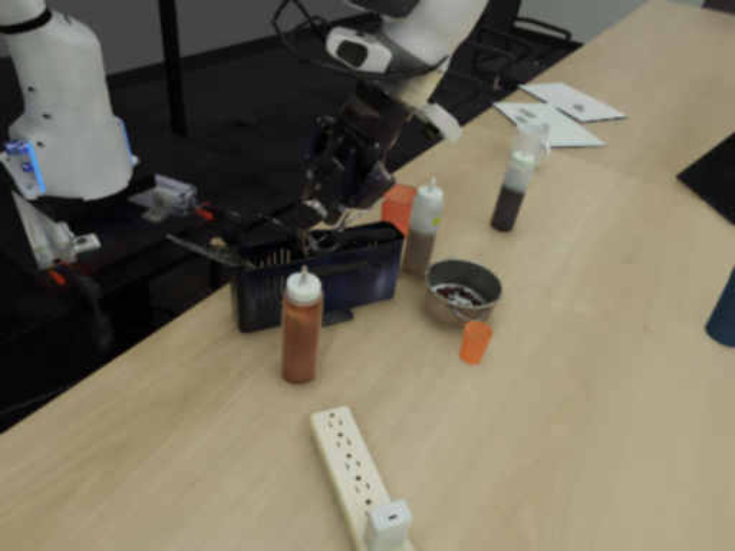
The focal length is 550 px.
Check: the spot at pixel <498, 170> nearer than 3000mm to camera?
Yes
I want to know how far the spot at pixel <42, 465> is from the small orange cup at <475, 329>.
556mm
Where along the depth axis is the spot at pixel <42, 465>, counting from the camera?
583mm
